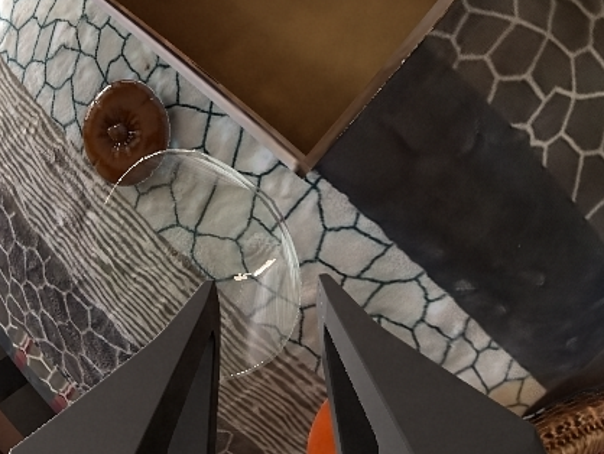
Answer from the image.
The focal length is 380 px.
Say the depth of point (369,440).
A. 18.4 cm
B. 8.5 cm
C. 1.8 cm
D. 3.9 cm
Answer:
B
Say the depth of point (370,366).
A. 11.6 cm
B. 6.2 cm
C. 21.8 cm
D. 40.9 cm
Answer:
B
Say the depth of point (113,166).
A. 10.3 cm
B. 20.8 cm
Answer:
B
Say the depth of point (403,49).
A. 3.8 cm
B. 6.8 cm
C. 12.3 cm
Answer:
C
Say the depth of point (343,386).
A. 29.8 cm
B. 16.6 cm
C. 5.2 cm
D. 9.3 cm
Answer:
D
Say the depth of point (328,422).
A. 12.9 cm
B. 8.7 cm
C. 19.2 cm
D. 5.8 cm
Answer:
C
